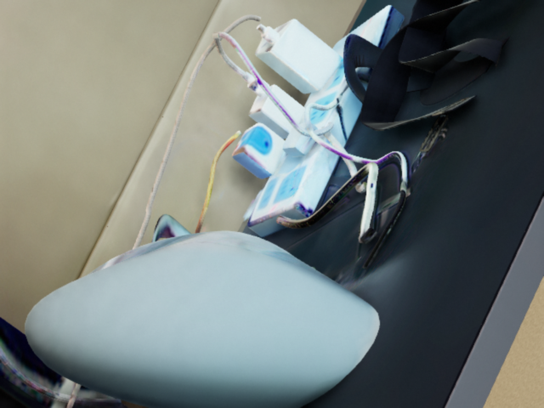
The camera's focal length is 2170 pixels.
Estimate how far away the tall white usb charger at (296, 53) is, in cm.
204.7
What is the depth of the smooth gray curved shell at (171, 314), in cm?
174.2
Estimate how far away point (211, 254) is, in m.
1.71
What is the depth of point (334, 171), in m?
1.89
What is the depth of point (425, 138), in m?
1.78
